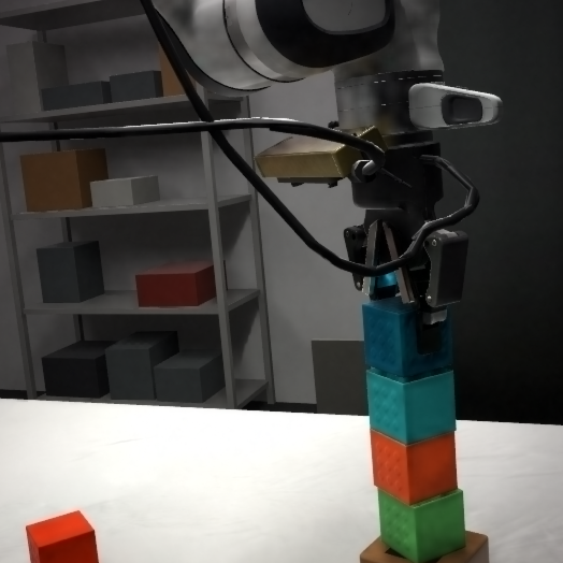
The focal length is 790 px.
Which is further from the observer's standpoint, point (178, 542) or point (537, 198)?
point (537, 198)

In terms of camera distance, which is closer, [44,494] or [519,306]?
[44,494]

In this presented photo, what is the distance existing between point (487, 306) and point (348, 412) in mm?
399

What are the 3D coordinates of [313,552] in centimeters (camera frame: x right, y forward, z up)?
(3.1, 79.2, -27.0)

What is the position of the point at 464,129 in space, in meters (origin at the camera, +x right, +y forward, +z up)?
(0.314, 1.359, 0.261)

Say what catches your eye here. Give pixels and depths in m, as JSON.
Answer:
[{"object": "green cube", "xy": [412, 525], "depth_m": 0.677}, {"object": "orange cube", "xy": [414, 470], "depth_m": 0.669}, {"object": "red cube", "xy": [56, 543], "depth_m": 0.742}, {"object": "blue cube", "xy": [394, 342], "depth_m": 0.654}]

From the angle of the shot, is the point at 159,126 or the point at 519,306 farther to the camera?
the point at 519,306

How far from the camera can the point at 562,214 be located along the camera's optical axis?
1324 millimetres

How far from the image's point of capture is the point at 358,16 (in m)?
0.56

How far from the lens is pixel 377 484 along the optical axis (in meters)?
0.71

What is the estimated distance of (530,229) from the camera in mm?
1345

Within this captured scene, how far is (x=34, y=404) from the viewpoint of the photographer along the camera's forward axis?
1356 mm

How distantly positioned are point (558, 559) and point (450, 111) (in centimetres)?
43.3

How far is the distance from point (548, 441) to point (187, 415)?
533 millimetres

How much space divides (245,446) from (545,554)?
0.45m

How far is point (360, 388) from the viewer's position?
1620 millimetres

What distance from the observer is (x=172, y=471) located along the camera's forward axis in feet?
3.36

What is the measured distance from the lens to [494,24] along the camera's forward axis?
1.30 m
